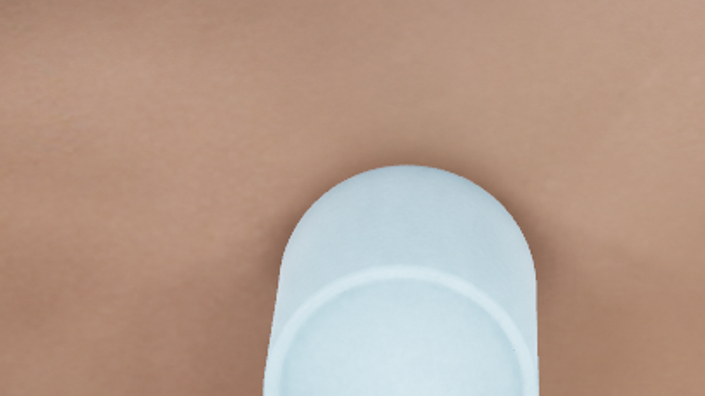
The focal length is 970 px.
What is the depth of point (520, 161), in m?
0.277
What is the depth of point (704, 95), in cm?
27.3
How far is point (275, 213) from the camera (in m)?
0.282
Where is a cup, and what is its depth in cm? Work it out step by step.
Pixel: (446, 381)
Edge pixels: (269, 343), (537, 343)
Size in pixels = 537 - 269 = 268 px
Physical size ~ 5.7 cm
Distance from the camera = focal length * physical size / size in pixels = 970 * 5.7 / 268 = 20.6 cm
